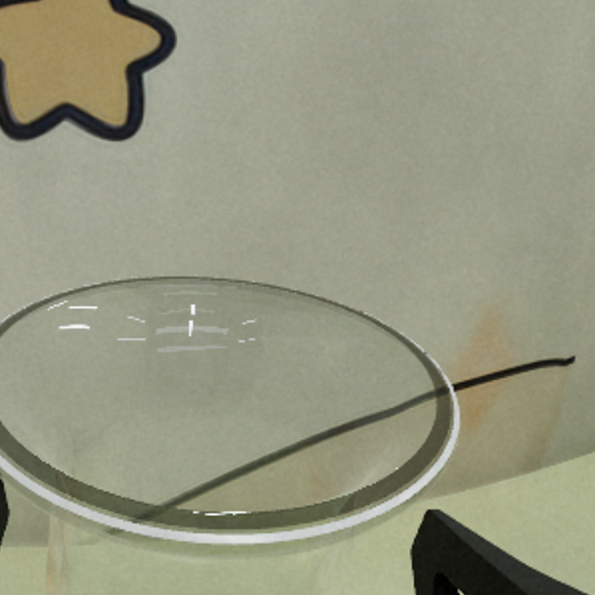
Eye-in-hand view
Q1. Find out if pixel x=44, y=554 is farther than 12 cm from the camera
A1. Yes.

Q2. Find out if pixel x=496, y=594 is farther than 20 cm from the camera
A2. No.

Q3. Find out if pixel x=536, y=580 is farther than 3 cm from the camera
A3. Yes.

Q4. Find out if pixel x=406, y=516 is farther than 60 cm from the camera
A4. No.

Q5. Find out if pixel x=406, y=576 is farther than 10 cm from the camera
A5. Yes.

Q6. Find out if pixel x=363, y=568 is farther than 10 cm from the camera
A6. Yes.

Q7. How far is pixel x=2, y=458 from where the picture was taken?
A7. Around 5.5 cm.

